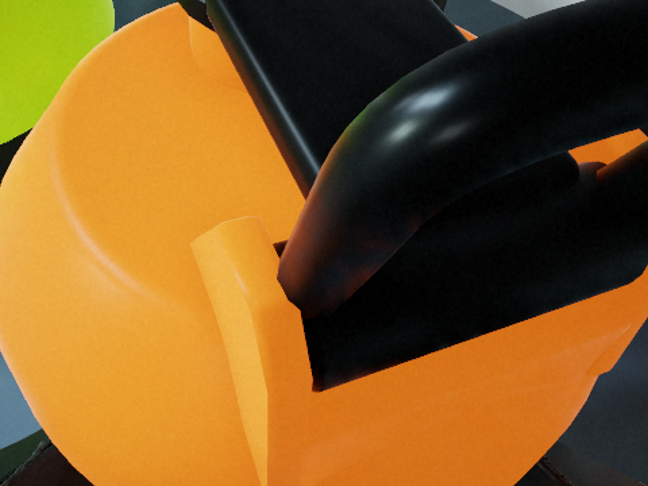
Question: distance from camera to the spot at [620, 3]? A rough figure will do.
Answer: 1 inch

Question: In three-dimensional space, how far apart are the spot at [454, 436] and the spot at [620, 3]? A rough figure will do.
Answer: 2 inches

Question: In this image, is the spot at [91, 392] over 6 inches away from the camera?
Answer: No

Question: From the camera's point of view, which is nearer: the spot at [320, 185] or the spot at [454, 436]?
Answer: The spot at [320, 185]

